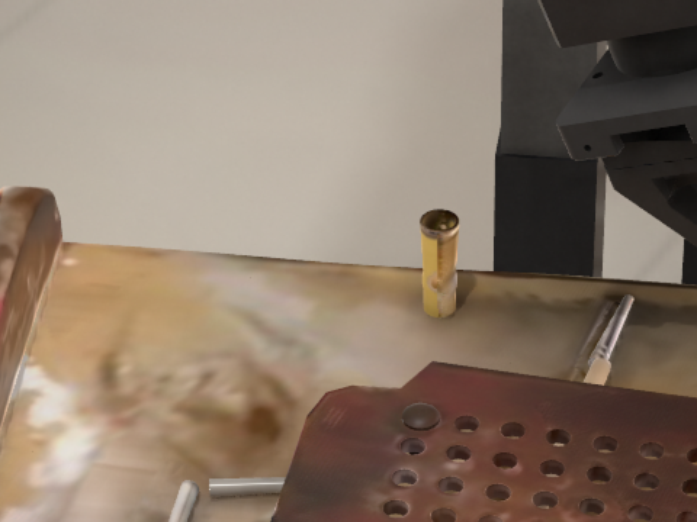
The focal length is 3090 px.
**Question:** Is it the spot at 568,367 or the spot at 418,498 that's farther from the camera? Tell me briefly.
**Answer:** Probably the spot at 568,367.

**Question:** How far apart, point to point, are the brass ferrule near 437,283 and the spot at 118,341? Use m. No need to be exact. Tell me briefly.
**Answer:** That's roughly 0.11 m.

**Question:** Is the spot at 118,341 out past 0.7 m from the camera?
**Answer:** Yes

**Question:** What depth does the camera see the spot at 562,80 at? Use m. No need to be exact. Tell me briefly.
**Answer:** Looks like 1.48 m.

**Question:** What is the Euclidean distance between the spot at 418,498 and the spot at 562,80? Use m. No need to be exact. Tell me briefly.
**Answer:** approx 0.61 m

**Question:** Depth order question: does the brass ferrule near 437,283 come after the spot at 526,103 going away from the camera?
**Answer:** No

